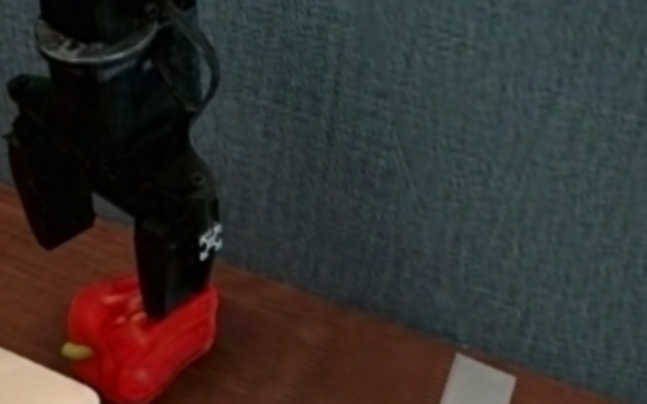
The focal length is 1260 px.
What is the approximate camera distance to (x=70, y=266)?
555 millimetres

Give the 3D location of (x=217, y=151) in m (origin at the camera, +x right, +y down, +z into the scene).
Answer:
(-0.045, -0.022, 0.538)

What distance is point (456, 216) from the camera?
1.662 ft

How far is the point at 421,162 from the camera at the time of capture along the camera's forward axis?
500 mm

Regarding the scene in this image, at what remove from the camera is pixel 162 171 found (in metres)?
0.420

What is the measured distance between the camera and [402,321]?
0.547 meters

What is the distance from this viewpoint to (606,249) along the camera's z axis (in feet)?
1.599

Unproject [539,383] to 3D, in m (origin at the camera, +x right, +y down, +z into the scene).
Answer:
(0.088, 0.074, 0.524)

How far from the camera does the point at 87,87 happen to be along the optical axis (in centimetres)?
40.8

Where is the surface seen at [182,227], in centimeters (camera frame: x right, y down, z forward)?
(-4.7, 0.9, 42.1)

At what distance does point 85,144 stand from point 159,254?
0.149 feet

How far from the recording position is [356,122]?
0.502m

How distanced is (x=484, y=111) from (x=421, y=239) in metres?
0.069

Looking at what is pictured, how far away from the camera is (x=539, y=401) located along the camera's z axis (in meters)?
0.515
